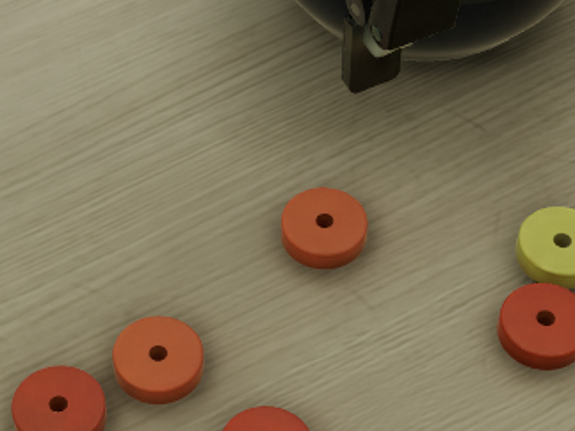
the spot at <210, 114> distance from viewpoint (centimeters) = 73.4
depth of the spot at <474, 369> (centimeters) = 65.5
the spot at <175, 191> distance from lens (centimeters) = 70.7
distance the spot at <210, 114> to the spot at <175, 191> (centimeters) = 4.7
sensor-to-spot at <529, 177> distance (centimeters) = 71.7
